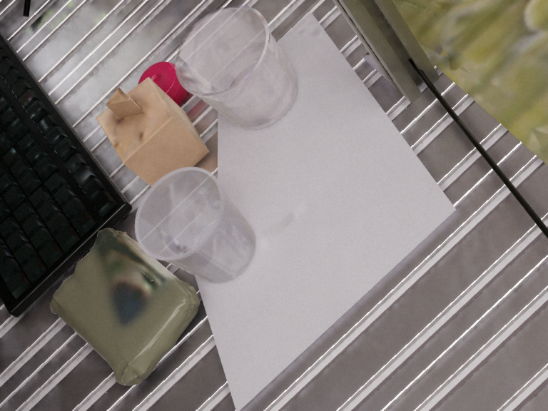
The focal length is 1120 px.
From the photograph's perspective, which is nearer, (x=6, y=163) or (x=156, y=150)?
(x=156, y=150)

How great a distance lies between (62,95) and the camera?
1.053 metres

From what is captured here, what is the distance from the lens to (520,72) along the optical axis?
0.832 metres

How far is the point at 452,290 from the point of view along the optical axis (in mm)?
780

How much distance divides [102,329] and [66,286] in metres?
0.059

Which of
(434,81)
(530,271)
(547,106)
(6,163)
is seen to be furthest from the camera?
(6,163)

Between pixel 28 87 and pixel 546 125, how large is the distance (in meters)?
0.497

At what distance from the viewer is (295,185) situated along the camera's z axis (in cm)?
87.9

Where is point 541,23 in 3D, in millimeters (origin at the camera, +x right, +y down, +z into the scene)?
(201, -136, 842)

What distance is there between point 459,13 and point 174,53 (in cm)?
26.9

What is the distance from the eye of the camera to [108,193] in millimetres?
953

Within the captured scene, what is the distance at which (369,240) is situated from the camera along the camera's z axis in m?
0.826

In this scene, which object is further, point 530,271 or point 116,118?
point 116,118

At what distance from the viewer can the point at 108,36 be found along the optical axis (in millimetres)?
1061

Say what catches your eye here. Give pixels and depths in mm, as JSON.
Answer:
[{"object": "green bag", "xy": [144, 298], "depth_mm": 867}, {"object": "paper", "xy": [315, 240], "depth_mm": 848}, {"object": "clear plastic cup", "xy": [241, 67], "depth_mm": 950}]

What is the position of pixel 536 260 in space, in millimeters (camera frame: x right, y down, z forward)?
(178, 37, 761)

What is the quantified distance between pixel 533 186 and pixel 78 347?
38.5 centimetres

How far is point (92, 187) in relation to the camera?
3.134ft
